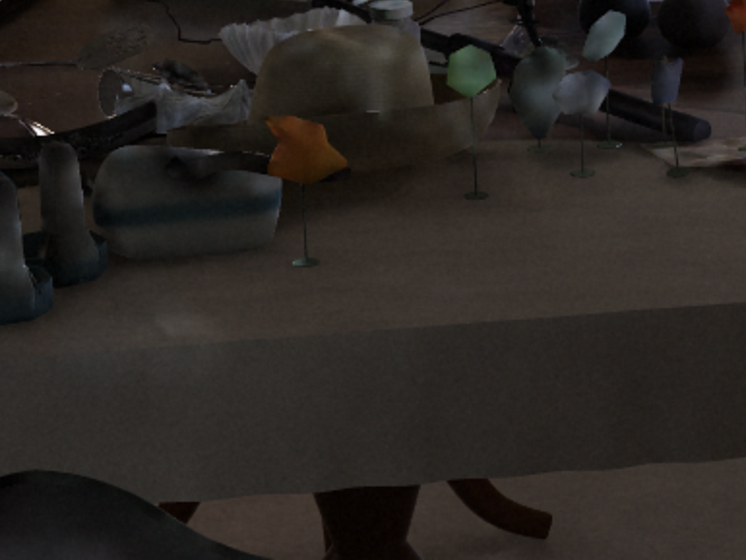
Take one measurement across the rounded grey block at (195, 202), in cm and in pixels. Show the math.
Physical size: about 17.0 cm
Endpoints: (91, 202), (280, 202)
Size in the image = 280 - 91 = 189 px
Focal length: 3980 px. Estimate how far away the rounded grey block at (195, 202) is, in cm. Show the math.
Depth = focal length * physical size / size in the image = 3980 * 17.0 / 189 = 358.0 cm
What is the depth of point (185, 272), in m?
3.540
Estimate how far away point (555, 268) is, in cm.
349.0
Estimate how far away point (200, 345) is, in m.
3.353
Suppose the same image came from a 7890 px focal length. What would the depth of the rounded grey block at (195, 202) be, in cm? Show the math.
Depth = focal length * physical size / size in the image = 7890 * 17.0 / 189 = 709.7 cm
